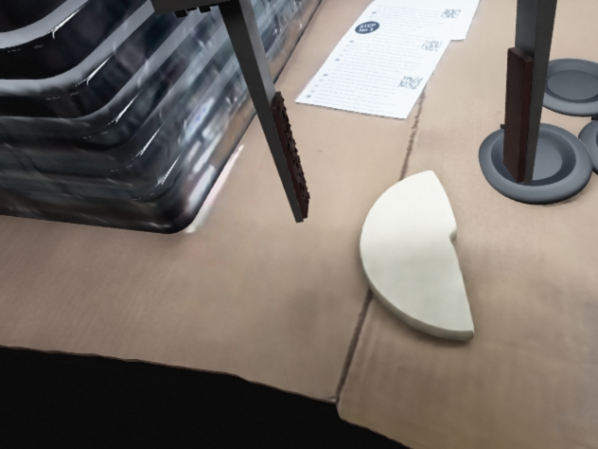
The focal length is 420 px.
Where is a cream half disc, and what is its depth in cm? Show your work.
Pixel: (413, 244)
Endpoints: (362, 270), (456, 254)
Apparent size = sqrt((456 - 362)^2 + (270 - 254)^2) = 95 px
Real size ≈ 4.9 cm
Depth = focal length * real size / apparent size = 420 * 4.9 / 95 = 21.7 cm
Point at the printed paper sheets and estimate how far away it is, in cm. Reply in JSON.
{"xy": [392, 47], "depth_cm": 35.9}
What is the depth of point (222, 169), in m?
0.298
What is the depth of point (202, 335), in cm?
22.6
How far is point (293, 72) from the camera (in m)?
0.369
